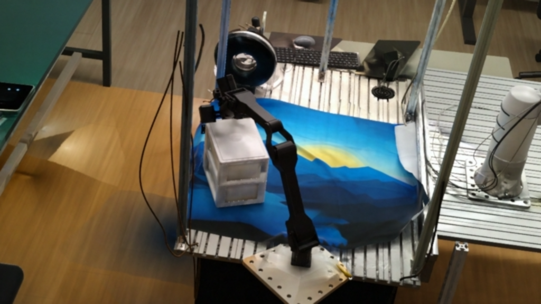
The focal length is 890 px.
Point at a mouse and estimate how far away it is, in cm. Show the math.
Position in the image: (299, 40)
Endpoints: (293, 41), (314, 41)
Size in pixels = 314 - 293 = 21 px
True size ≈ 9.7 cm
Distance from the camera = focal length · true size / size in pixels = 890 · 9.7 / 21 = 411.1 cm
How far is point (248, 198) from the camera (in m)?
3.059
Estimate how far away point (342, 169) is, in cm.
325.8
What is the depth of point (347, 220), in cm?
304.0
